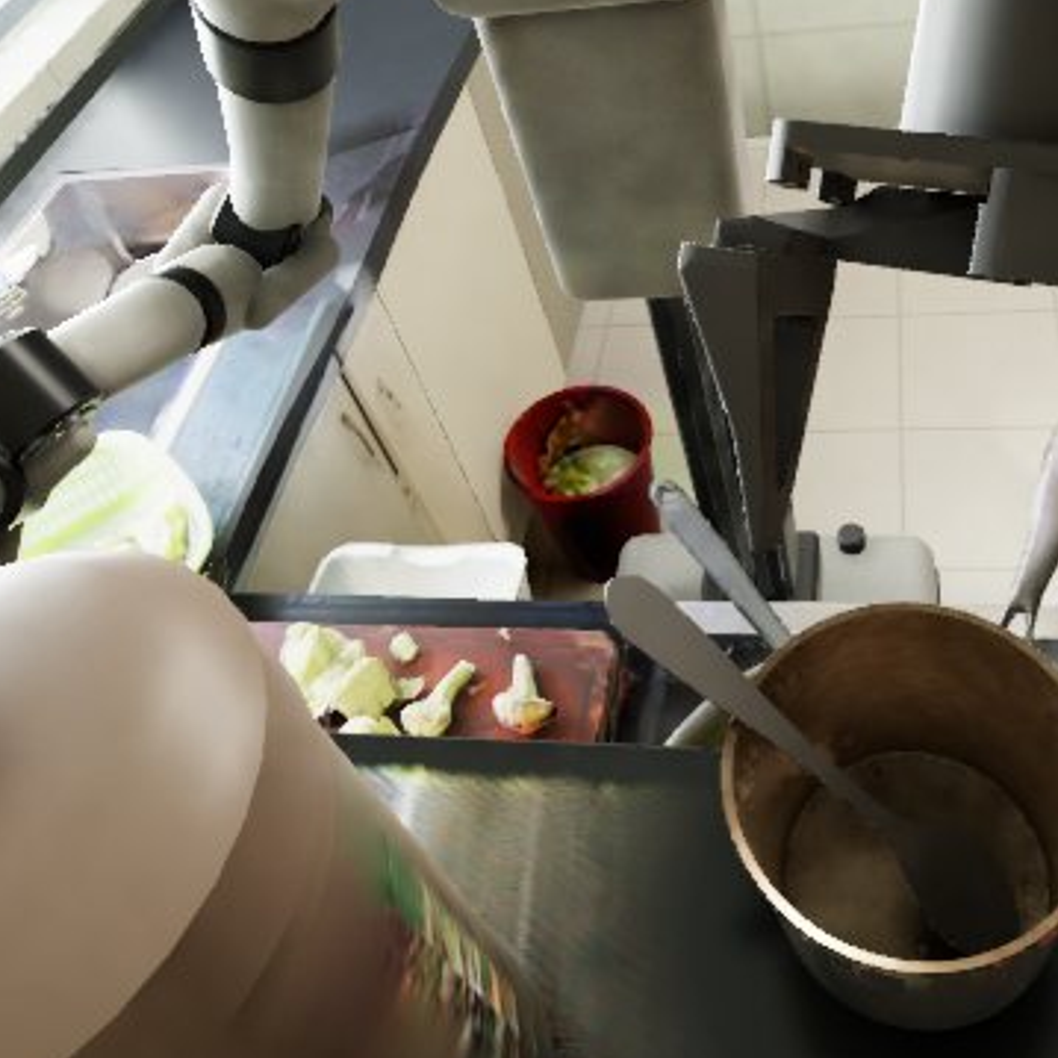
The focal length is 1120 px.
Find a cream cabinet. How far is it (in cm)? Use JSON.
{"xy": [437, 287], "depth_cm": 155.3}
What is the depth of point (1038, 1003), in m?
0.26
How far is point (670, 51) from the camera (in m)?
0.77
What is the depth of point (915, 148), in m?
0.23
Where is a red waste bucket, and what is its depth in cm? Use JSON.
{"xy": [596, 534], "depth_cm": 176.5}
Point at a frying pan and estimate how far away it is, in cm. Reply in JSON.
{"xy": [1035, 570], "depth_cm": 70.4}
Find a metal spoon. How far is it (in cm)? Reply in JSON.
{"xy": [971, 903], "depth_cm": 26.1}
